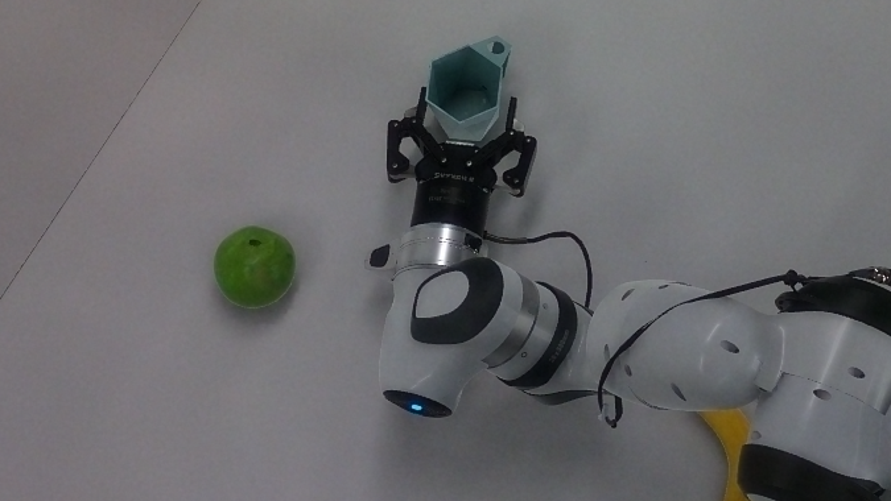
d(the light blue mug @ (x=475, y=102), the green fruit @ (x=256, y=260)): 30 cm
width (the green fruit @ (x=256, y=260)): 8 cm
